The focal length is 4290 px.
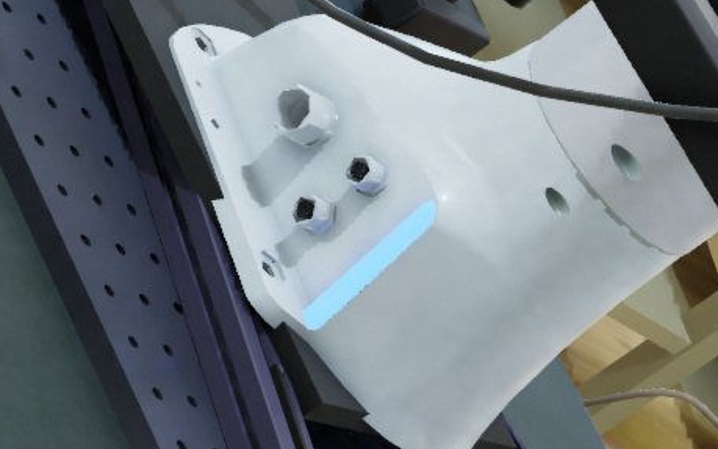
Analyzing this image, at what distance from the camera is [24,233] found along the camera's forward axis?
5.781 feet

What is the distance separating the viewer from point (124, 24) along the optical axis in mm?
1861

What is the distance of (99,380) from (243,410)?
0.229 ft

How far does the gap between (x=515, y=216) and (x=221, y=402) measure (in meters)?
0.14

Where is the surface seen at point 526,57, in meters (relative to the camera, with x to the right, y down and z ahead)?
(0.071, -0.071, 1.805)

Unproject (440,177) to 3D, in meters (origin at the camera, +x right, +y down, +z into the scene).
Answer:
(0.034, -0.020, 1.790)

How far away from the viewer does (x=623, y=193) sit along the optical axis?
1.77 meters

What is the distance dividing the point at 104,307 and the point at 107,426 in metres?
0.06

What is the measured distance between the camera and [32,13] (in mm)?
1865

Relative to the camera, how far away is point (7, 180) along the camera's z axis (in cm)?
177.8

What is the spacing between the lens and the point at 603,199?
1.77 m

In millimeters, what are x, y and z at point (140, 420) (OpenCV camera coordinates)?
(-88, 78, 1724)

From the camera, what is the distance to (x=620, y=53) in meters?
1.76

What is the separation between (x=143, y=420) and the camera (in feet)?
5.65

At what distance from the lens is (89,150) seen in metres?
1.83
